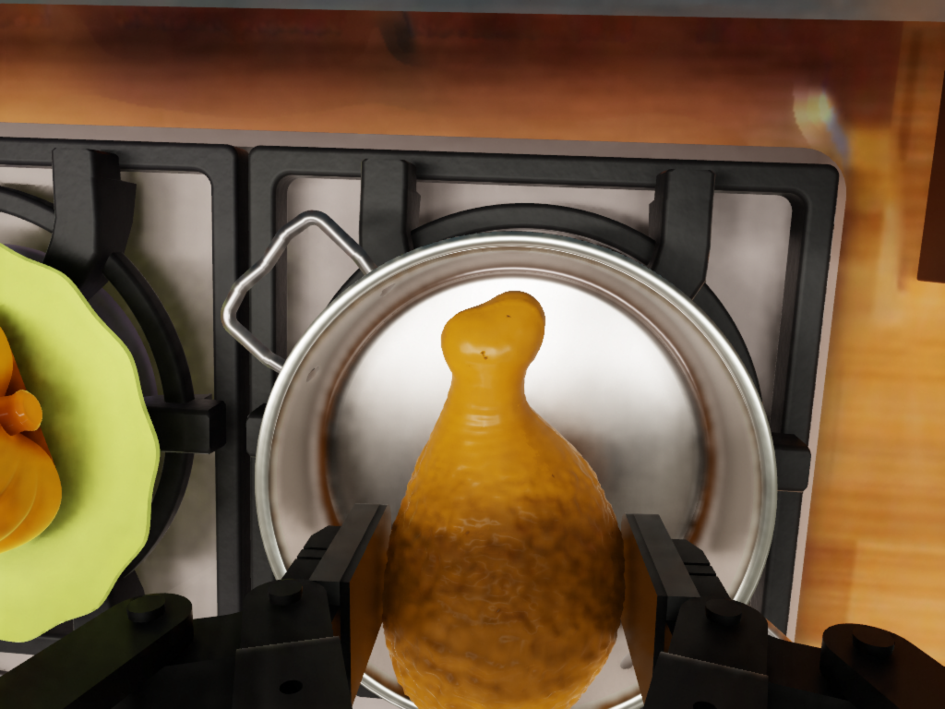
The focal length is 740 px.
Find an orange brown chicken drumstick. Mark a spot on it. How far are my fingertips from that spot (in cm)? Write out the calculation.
Where the fingertips would meet: pixel (503, 562), depth ≈ 14.9 cm
Orange brown chicken drumstick: pixel (542, 573), depth ≈ 12.7 cm
Forward = object depth - fingertip depth = 12.7 - 14.9 = -2.2 cm
Right of the fingertips ≈ 0.6 cm
Down from the fingertips ≈ -0.4 cm
Distance = sqrt(forward^2 + right^2 + down^2) = sqrt((-2.2)^2 + 0.6^2 + (-0.4)^2) = 2.3 cm
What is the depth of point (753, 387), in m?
0.147
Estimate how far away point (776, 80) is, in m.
0.199
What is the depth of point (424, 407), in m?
0.181
